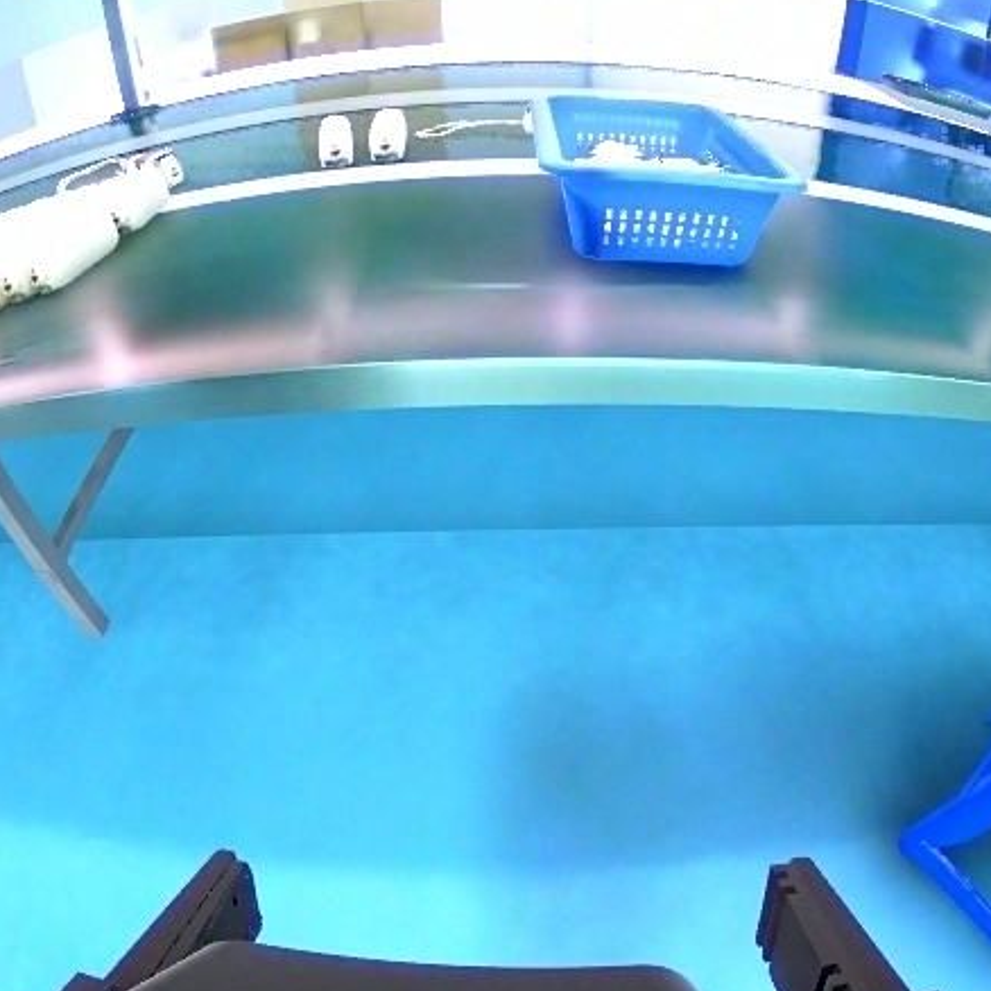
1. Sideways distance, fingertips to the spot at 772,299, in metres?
0.15 m to the right.
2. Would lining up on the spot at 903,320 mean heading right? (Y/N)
Y.
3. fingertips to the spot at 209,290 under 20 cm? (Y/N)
N.
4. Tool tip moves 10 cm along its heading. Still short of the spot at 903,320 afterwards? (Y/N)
Y.
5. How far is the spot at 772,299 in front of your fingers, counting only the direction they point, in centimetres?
Roughly 30 cm.
